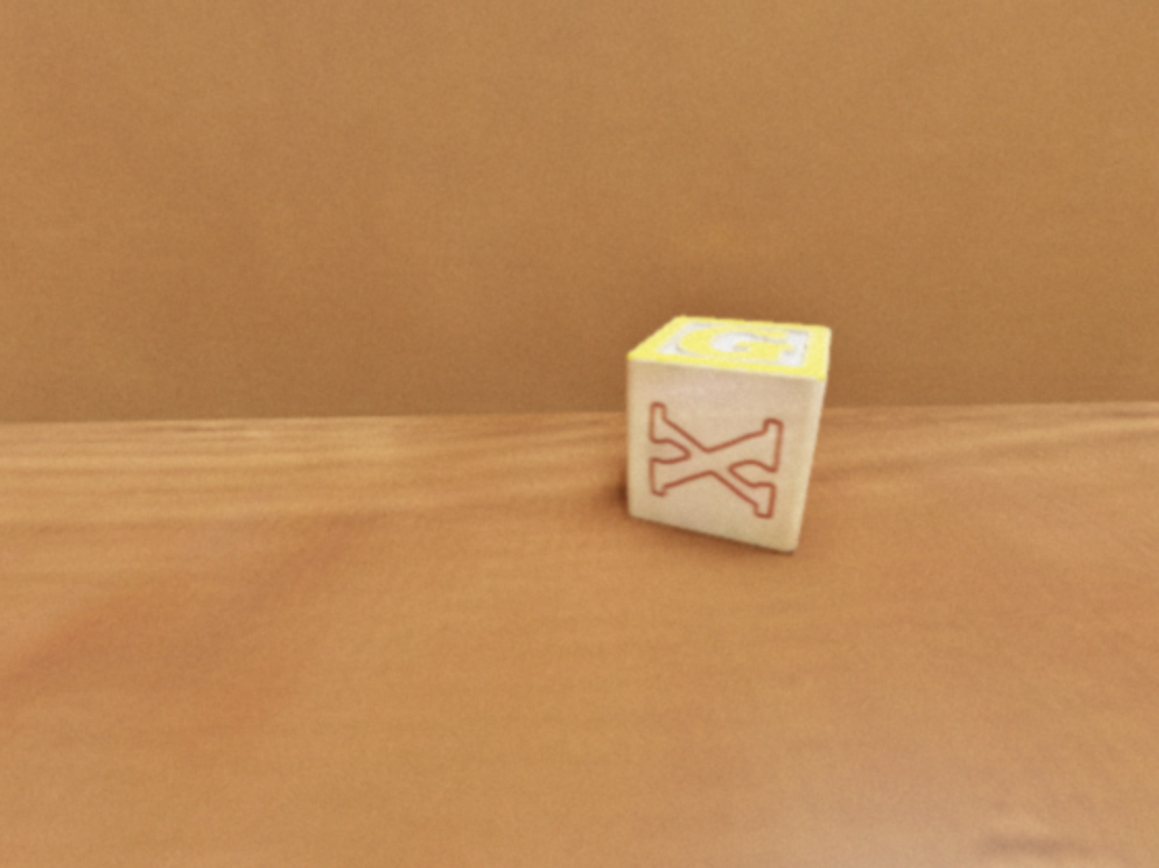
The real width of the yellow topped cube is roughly 2.9 centimeters.
